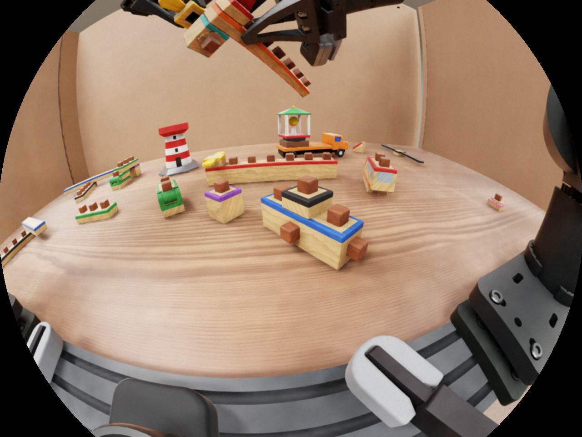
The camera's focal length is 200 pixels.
Q1. Tell me the distance from the viewpoint to the blue-trimmed wooden block at column 345, row 243. Give it in millimetres.
A1. 141

Q2. Under 100 mm from the camera, the green-edged wooden block at column 112, row 208? (yes/no)
A2. no

Q3. Verify: the teal-striped wooden block at column 197, row 35 has smaller depth from the camera than the orange-trimmed wooden beam at column 276, row 54. (yes/no)
A3. yes

Q4. Is pixel column 389, row 79 at a shallower depth than pixel column 191, row 52? (yes/no)
A4. no

Q5. Could you work out the distance between the green-edged wooden block at column 112, row 208 and the blue-trimmed wooden block at column 345, row 243 (millimetres)?
A5. 347

Q6. What distance separates pixel column 518, row 232 from the camera (millimetres)?
A6. 171

Q7. Find which of pixel column 149, row 238 and pixel column 264, row 29 lies farther from the camera.
A7. pixel column 264, row 29

Q8. If I'm looking through this camera, how far away is pixel column 480, row 331 (millimetres)?
A8. 62

